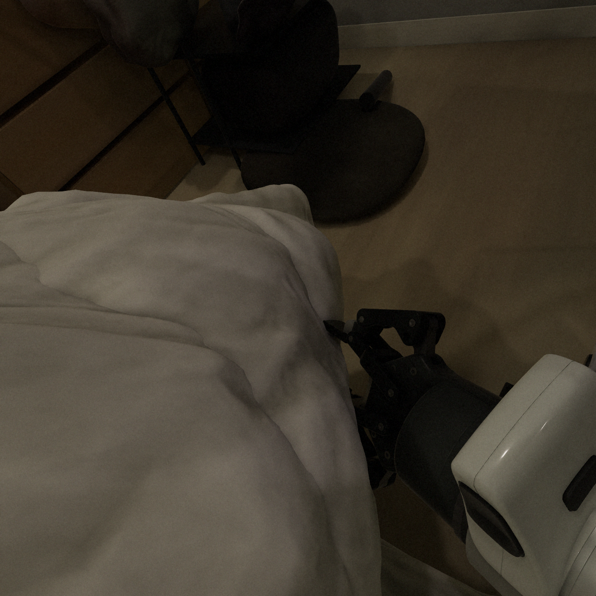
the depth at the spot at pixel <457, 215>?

1067 mm

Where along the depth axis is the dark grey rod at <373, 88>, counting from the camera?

1296 mm

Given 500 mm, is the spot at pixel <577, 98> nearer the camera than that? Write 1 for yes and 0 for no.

0

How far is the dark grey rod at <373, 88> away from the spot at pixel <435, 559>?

1360 mm

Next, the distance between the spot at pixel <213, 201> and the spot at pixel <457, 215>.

849 mm

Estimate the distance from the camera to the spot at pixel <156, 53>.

1087 mm

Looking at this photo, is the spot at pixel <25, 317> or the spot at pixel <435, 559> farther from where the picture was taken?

The spot at pixel <435, 559>

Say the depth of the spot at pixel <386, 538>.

688 mm

